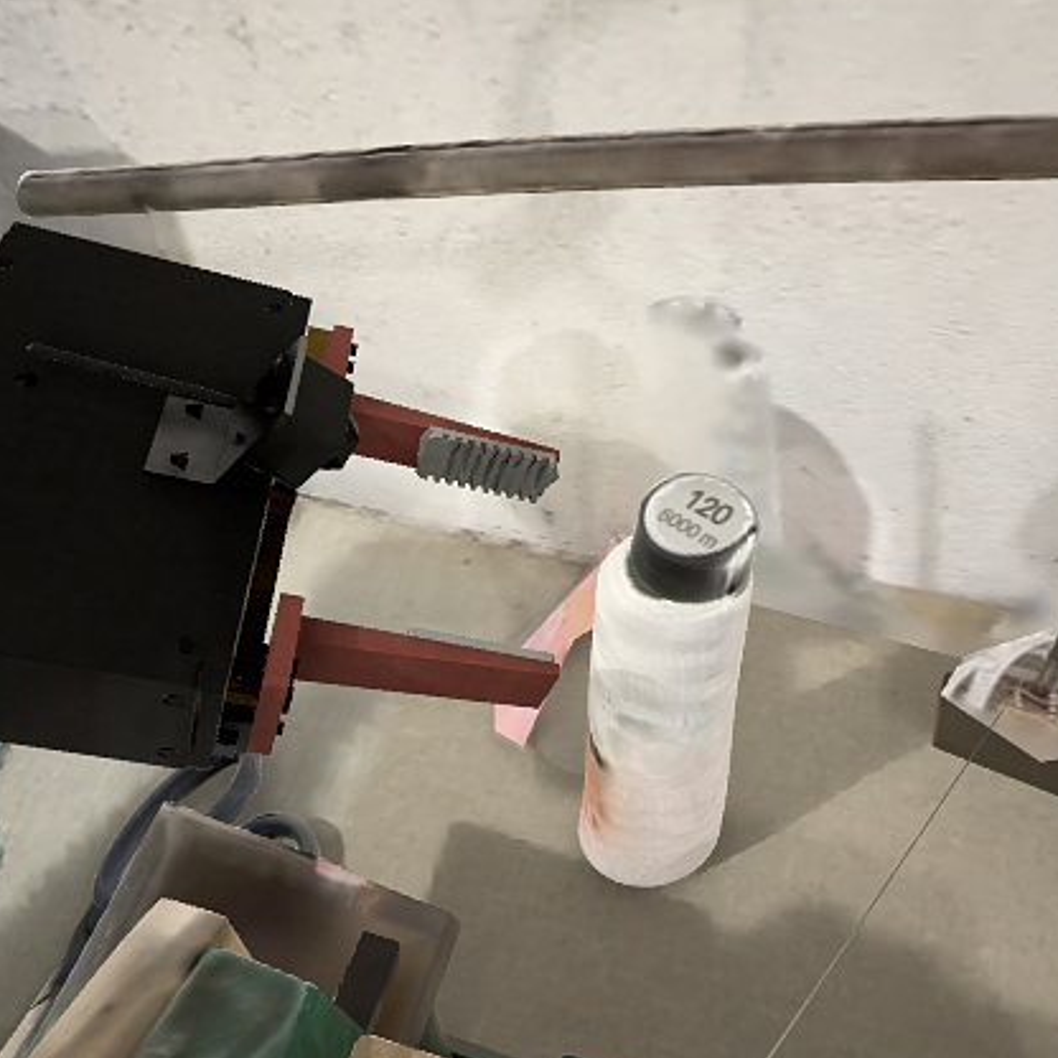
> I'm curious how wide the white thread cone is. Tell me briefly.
The white thread cone: about 0.048 m.
